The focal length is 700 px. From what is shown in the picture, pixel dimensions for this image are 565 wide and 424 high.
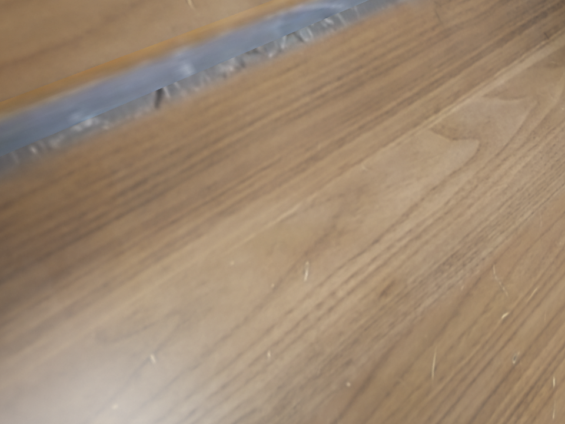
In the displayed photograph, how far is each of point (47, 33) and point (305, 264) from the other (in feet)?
0.477

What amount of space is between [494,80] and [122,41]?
0.789 ft

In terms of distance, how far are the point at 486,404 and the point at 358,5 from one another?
0.731 ft

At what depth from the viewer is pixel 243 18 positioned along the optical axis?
1.074ft

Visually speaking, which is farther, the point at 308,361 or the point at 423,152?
the point at 423,152

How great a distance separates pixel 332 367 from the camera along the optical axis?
315 millimetres

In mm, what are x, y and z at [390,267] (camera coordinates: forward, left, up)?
(348, -54, -28)

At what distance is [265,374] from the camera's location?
0.296m

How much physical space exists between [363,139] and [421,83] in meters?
0.060

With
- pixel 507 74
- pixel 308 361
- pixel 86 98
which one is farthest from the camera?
pixel 507 74

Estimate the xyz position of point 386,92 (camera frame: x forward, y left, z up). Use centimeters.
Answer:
(37.1, -5.6, 6.4)

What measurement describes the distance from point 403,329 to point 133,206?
149 mm

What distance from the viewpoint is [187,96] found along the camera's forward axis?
11.89 inches

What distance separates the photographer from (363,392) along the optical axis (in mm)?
322

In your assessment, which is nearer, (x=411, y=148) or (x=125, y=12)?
(x=125, y=12)

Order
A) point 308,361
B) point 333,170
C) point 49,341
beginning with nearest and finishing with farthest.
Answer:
point 49,341
point 308,361
point 333,170

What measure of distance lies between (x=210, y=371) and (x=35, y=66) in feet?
0.451

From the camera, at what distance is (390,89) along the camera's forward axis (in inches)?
14.71

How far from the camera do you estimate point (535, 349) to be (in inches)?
15.63

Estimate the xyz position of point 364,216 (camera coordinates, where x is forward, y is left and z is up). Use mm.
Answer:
(345, -41, -2)

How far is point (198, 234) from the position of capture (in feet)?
0.956

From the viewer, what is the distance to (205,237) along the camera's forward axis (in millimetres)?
293

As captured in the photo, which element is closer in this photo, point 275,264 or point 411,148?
point 275,264
